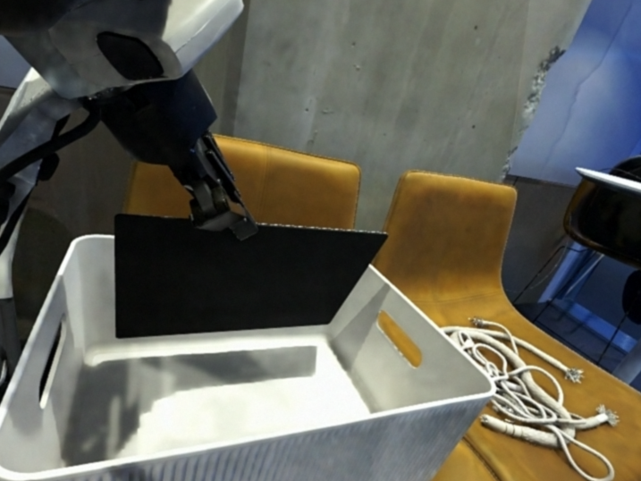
Q: Compute the depth of the spot at column 559, row 448 in camera coordinates.
A: I'd estimate 50.4 cm.
Q: How far does the camera sit from the tangled white cord at column 494, row 370?
A: Looks like 60.4 cm.
Q: What's the range from the camera to the thick white rope at column 510, row 428?
A: 47.8 cm, roughly.
Q: How far apart, point to point, are the thick white rope at column 510, row 428 and the tangled white cord at column 494, row 370?
A: My estimate is 13.7 cm.
